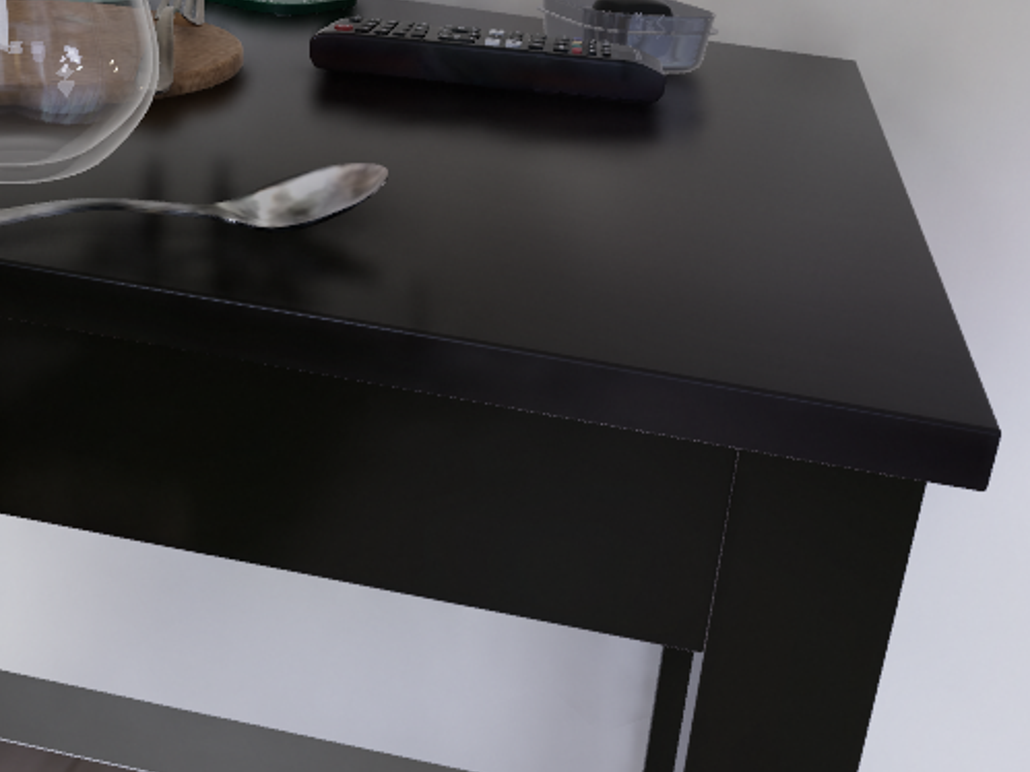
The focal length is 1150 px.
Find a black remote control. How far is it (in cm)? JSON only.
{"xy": [413, 54], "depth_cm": 55.5}
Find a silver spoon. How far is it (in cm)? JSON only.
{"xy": [296, 207], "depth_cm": 36.8}
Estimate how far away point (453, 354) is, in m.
0.302
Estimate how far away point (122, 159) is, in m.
0.407
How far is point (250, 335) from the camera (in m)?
0.310
